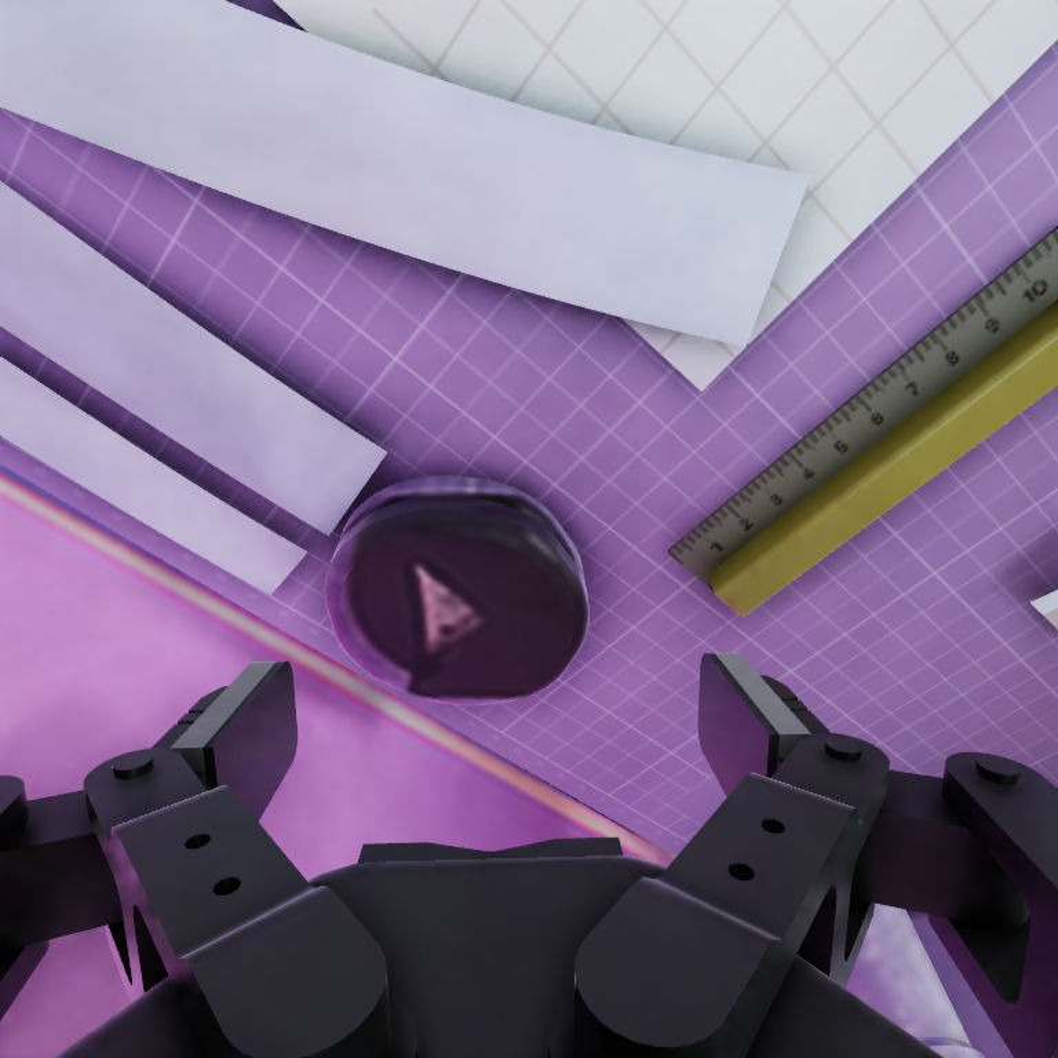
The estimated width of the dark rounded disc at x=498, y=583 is 6.5 centimetres.
